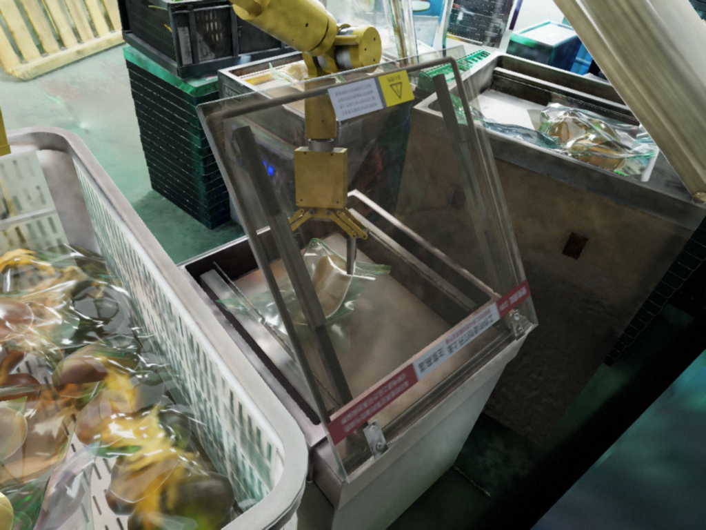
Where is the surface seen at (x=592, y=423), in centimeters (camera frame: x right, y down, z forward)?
(72.9, 48.2, 142.8)

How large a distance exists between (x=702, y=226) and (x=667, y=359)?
2.094ft

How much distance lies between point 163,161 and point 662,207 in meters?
1.683

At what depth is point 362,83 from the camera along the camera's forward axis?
23.92 inches

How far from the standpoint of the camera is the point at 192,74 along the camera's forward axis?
149.6cm

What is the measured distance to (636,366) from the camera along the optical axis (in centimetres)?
160.8

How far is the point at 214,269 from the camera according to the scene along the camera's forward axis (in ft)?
2.952

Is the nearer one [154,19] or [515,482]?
[515,482]

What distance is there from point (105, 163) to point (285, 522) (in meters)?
2.208

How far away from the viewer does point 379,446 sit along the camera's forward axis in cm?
61.0

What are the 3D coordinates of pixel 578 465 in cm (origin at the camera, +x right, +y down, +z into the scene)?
(63.5, 56.5, 132.4)

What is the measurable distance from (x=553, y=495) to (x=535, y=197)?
2.801ft

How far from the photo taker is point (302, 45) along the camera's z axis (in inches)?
23.76

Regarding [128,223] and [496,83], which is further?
[496,83]

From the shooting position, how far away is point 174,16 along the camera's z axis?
4.478ft

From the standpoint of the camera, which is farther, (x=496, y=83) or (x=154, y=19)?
(x=154, y=19)

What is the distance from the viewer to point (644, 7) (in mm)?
717
